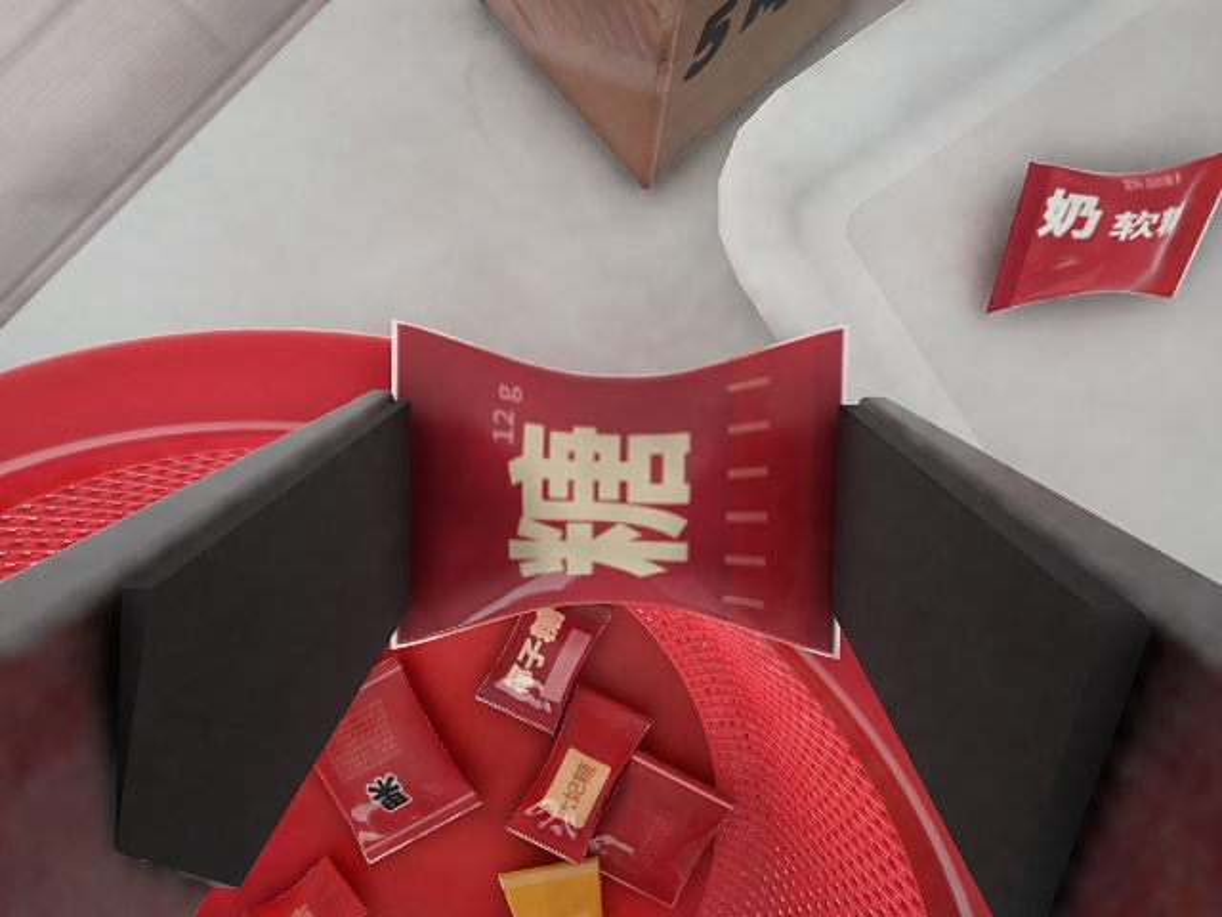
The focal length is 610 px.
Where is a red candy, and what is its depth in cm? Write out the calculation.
Location: (596, 755)
Opposite edges: (542, 847), (615, 701)
Size in the image = √((615 - 542)² + (847 - 701)²) = 163 px
True size ≈ 6.3 cm
Distance = focal length × true size / size in the image = 610 × 6.3 / 163 = 23.6 cm
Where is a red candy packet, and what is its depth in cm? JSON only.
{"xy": [569, 446], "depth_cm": 7.6}
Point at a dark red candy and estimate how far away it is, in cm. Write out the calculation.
Location: (552, 646)
Opposite edges: (511, 636), (578, 669)
Size in the image = √((578 - 511)² + (669 - 636)²) = 75 px
True size ≈ 2.8 cm
Distance = focal length × true size / size in the image = 610 × 2.8 / 75 = 22.8 cm
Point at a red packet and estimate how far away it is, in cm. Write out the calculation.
Location: (417, 780)
Opposite edges: (329, 790), (434, 731)
Size in the image = √((434 - 329)² + (790 - 731)²) = 120 px
True size ≈ 4.5 cm
Distance = focal length × true size / size in the image = 610 × 4.5 / 120 = 22.9 cm
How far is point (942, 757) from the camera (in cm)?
5.5
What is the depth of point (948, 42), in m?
0.131
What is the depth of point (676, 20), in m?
0.140
